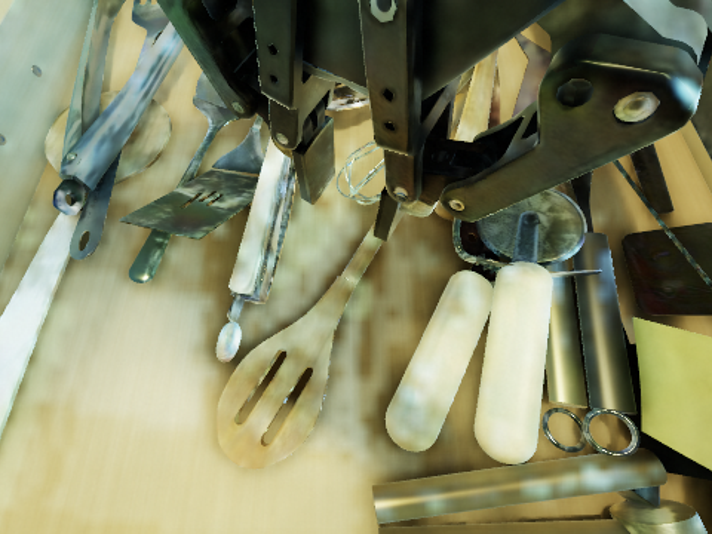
> In this picture, how far from the camera is the wooden slotted spoon seen at (x=252, y=450)? Tell me briefly.
17.8 centimetres or so.
> Does the cream handled utensil seen at (x=442, y=364) appear closer to the camera than the point at (x=499, y=143) in this picture? Return a boolean.
False
> the depth at the point at (x=91, y=162)? Tell me briefly.
Roughly 22.9 centimetres.
> Give me the range from the camera to the point at (x=307, y=157). Tell me briefly.
13.2 centimetres, roughly.
